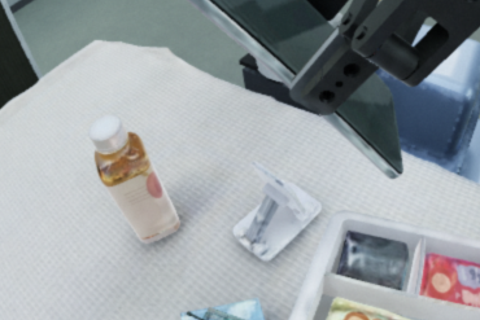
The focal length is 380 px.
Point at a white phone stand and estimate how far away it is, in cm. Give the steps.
Position in the image: (286, 218)
Endpoints: (244, 246), (289, 182)
Apparent size = √((289 - 244)² + (246 - 182)²) = 78 px
Physical size ≈ 10.1 cm
Depth = focal length · physical size / apparent size = 380 · 10.1 / 78 = 49.2 cm
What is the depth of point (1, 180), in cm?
58.3
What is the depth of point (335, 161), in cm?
55.2
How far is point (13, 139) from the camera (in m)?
0.657
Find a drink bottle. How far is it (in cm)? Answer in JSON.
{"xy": [123, 171], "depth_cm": 38.3}
